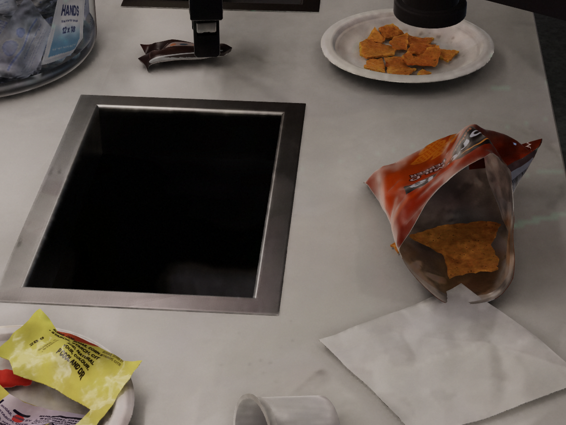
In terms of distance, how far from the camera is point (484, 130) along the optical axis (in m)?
0.924

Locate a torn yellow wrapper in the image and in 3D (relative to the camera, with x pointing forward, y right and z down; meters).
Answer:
(64,365), at (0.790, -0.128, 0.090)

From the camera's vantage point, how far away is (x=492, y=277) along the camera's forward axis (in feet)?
2.946

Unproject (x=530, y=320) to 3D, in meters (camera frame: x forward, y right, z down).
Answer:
(0.864, 0.159, 0.070)

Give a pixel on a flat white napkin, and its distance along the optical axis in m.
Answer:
(458, 361), 0.819 m

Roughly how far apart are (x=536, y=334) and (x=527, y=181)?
188mm

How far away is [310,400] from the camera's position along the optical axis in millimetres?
741

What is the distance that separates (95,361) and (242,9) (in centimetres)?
55.5

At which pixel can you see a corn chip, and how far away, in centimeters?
(474,257), 90.4 centimeters

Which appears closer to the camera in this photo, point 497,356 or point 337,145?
point 497,356

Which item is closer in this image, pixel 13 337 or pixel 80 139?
pixel 13 337

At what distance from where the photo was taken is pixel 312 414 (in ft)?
2.400

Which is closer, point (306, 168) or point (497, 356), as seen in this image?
point (497, 356)

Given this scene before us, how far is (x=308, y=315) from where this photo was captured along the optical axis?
86.8 cm

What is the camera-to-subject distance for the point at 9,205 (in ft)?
3.215

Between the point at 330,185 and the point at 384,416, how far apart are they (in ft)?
0.849

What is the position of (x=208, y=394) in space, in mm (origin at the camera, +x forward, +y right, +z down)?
(802, -45, 109)

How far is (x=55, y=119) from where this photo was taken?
108.9 centimetres

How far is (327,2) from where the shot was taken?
128.5 cm

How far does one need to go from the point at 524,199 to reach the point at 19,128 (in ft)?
1.318

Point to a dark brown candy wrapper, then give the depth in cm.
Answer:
(182, 53), 116.0 cm
